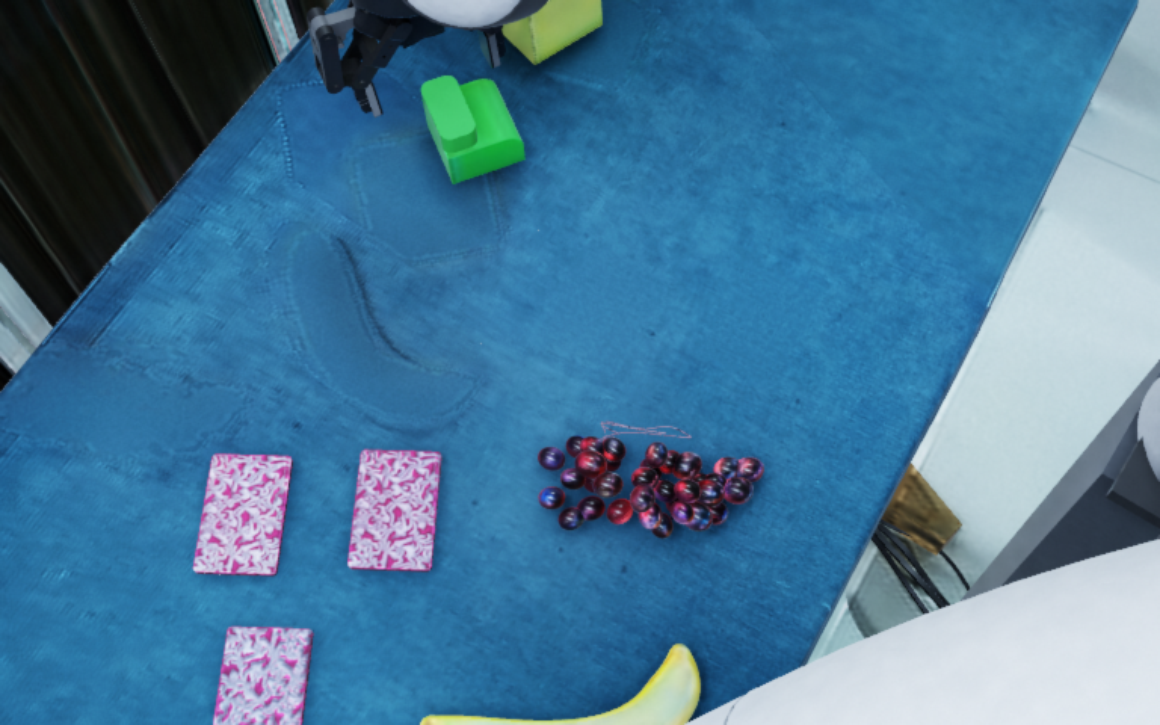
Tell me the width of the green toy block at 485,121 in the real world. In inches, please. 2.5 inches
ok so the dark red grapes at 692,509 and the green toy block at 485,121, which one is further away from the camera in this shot the green toy block
